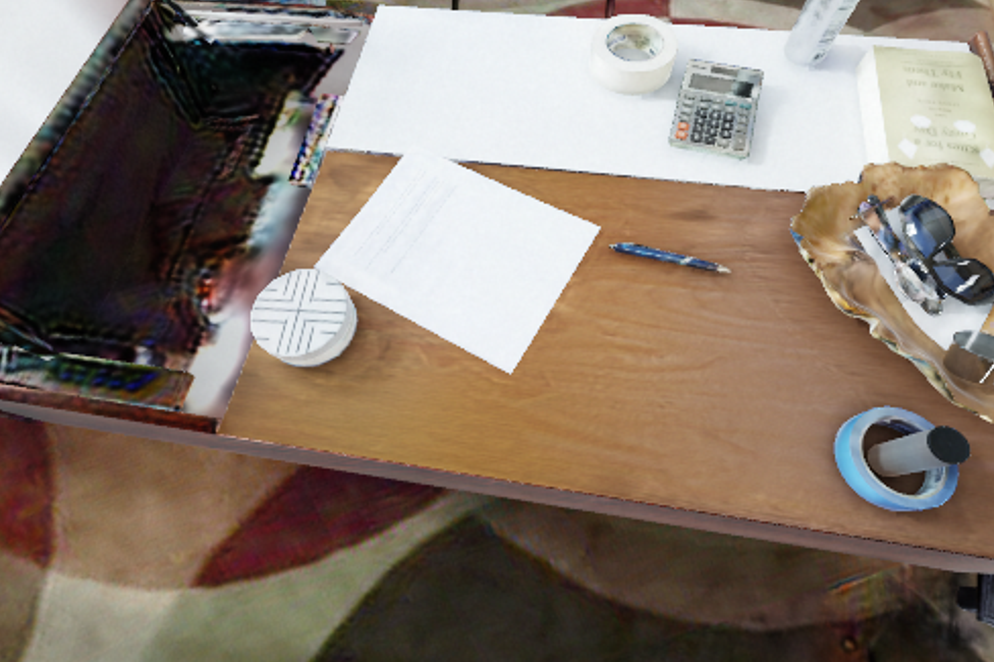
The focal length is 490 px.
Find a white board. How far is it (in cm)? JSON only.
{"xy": [817, 125], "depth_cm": 64.5}
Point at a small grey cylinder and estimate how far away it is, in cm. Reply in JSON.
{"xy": [891, 453], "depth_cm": 44.8}
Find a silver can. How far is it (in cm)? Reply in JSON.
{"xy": [803, 41], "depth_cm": 65.8}
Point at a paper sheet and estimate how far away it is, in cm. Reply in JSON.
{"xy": [489, 280], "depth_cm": 57.8}
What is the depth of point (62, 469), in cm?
92.8
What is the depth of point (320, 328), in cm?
52.0
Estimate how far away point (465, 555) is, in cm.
83.5
